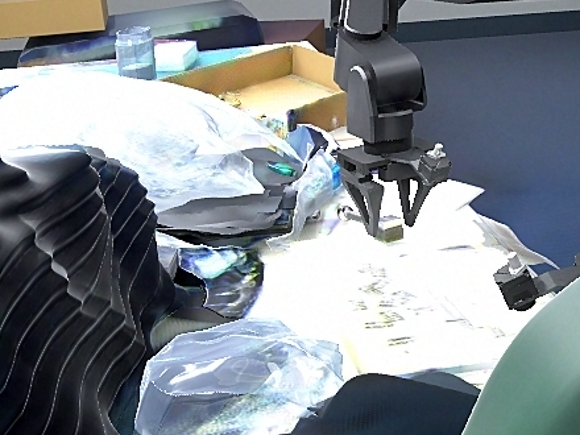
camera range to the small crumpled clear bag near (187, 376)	29 inches.
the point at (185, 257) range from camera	39 inches.
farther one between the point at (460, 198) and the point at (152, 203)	The point at (460, 198).
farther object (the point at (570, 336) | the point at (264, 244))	The point at (264, 244).
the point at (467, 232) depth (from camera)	42 inches.
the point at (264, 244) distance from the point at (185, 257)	5 inches.
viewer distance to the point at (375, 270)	39 inches.
